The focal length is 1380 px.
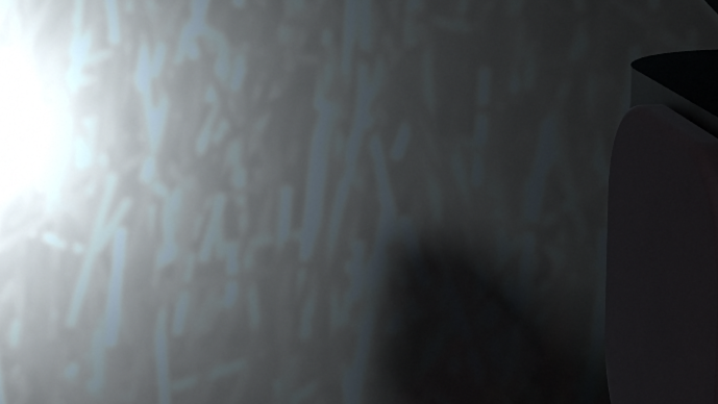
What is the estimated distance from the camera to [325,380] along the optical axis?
0.340 meters

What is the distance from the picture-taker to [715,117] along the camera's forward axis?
99 mm

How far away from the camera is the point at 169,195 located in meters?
0.340

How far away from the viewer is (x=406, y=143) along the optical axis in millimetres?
341

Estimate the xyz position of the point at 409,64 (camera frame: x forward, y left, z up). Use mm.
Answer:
(341, -12, 34)

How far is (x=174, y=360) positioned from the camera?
33.9 cm

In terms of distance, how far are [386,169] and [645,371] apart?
231mm

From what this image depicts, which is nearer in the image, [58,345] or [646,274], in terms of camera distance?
[646,274]

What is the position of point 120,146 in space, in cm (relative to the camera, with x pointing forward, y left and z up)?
(34.0, 5.9, 1.4)

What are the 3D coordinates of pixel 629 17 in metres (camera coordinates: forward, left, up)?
(0.342, -0.066, 0.045)

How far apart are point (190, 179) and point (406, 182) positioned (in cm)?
5.4

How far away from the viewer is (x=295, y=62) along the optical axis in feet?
1.117

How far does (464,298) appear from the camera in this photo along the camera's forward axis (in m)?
0.341

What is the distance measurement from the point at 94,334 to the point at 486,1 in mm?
127

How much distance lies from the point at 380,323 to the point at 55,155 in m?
0.091

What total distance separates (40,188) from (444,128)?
0.102 m

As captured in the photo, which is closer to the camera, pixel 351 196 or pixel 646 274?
pixel 646 274

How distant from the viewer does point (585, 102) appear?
1.120 feet

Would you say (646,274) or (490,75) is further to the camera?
(490,75)

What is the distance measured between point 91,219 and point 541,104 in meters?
0.115

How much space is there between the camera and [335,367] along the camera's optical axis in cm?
34.0
